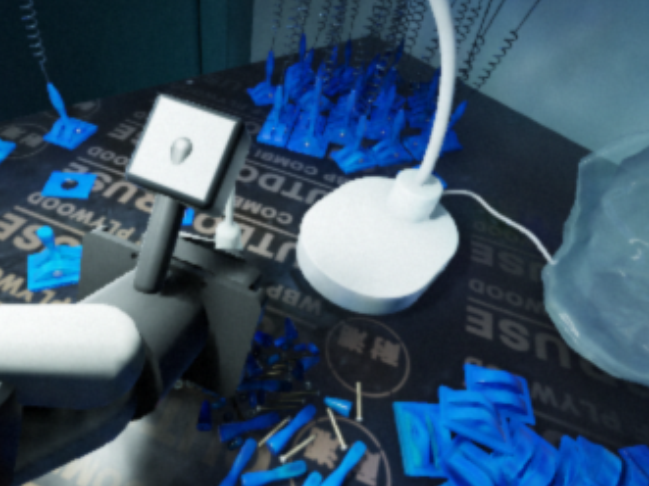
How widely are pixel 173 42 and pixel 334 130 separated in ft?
1.257

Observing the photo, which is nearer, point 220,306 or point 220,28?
point 220,306

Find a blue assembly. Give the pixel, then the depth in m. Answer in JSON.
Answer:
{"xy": [338, 132], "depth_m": 0.466}

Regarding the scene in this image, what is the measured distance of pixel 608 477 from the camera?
25.0 cm

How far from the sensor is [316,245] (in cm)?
32.0

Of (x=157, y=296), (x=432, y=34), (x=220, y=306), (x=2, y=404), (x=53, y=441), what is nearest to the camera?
(x=2, y=404)

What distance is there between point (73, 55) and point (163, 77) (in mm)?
189

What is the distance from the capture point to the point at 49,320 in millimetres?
117

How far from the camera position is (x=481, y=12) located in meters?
0.615

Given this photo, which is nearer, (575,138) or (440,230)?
(440,230)

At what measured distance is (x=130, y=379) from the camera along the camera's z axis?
0.136 metres

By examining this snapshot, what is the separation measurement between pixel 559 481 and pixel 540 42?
54.9 cm

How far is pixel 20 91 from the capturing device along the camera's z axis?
30.02 inches

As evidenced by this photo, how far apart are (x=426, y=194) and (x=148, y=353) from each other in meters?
0.265

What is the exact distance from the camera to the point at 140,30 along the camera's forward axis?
631mm

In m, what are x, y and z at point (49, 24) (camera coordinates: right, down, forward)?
(-0.507, -0.402, 0.647)

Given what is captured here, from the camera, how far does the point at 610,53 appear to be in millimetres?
536

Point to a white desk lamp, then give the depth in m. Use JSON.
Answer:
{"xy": [389, 226], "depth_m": 0.353}

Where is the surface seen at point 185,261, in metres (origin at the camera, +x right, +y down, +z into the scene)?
(-0.072, 0.010, 0.188)
